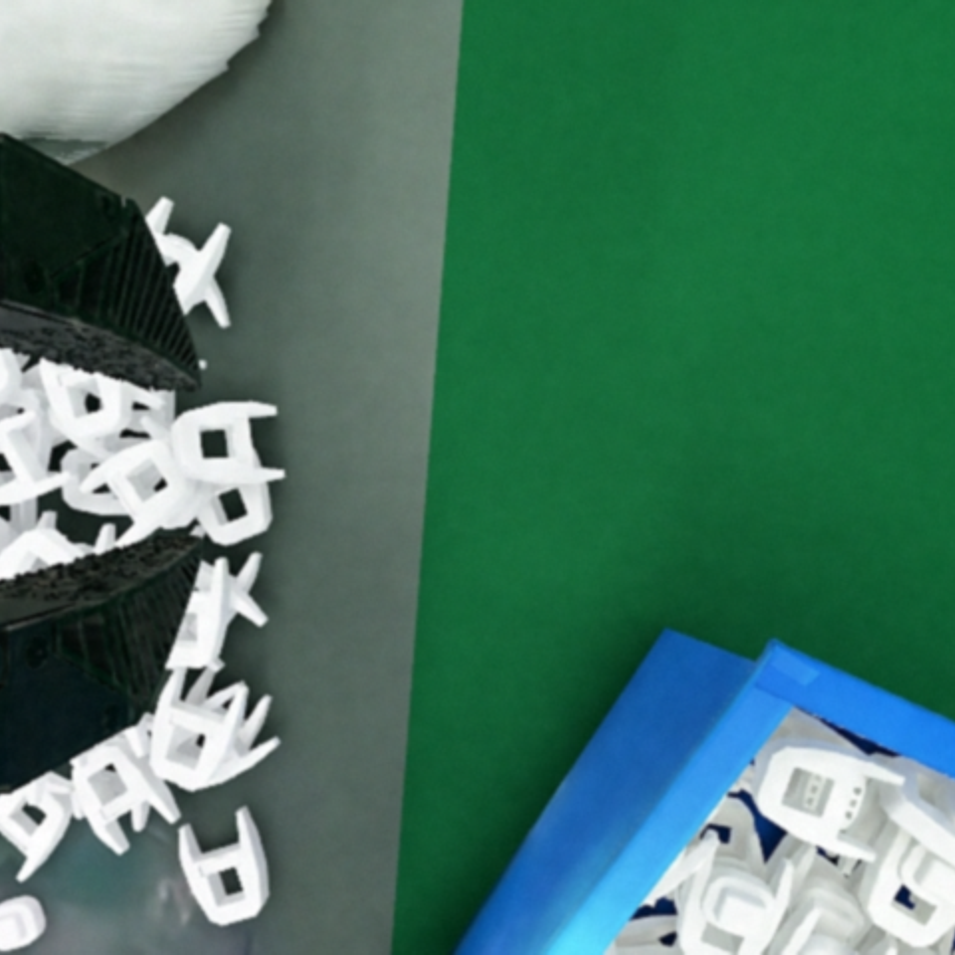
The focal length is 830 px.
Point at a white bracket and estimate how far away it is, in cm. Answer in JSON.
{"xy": [191, 444], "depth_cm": 22.3}
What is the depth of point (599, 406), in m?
0.236
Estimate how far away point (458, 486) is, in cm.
24.0
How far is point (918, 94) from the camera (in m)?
0.225
